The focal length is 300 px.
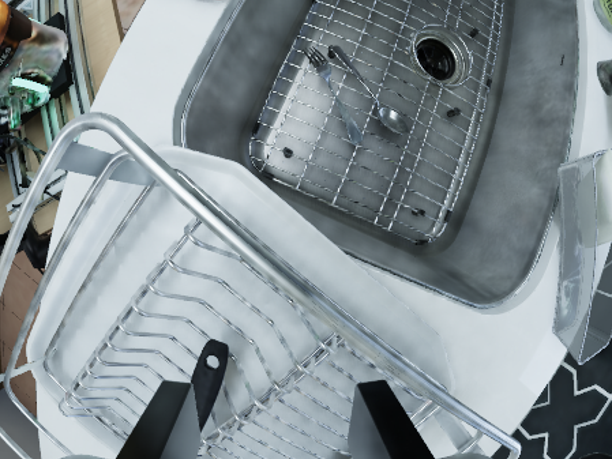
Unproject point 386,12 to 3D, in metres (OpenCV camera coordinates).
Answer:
(0.161, -0.391, 0.446)

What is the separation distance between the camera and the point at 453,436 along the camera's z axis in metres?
0.217

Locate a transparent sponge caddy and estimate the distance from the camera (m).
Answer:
(597, 298), 0.244 m

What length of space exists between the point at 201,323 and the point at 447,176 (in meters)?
0.452

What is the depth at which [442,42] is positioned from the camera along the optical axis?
46.9 cm

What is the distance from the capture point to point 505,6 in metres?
0.435

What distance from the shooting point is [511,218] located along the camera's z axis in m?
0.353

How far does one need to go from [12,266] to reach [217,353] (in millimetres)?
1810

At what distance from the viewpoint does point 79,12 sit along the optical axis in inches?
14.04

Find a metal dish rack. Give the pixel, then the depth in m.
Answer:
[78, 160], 0.126 m

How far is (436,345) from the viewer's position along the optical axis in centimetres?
26.8

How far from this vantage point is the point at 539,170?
0.320 metres

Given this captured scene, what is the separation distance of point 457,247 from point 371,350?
39.4 cm

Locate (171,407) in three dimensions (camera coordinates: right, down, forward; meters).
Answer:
(-0.026, 0.037, 0.049)

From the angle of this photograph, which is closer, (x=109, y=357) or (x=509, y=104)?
(x=109, y=357)

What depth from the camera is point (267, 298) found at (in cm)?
25.1

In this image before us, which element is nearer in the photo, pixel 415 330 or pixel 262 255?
pixel 262 255

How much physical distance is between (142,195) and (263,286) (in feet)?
0.405

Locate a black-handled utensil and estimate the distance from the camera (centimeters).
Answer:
[205, 398], 20.3 centimeters

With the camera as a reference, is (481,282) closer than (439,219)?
Yes

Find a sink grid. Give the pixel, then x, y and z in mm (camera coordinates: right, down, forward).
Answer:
(286,151), at (-28, -117, 446)
